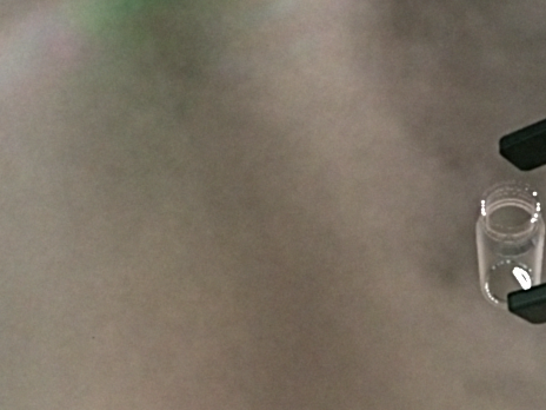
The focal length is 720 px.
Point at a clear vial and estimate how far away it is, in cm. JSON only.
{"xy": [512, 252], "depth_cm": 28.3}
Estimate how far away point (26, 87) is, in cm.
47.7
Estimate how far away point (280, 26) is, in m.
0.45
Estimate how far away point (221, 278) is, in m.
0.38
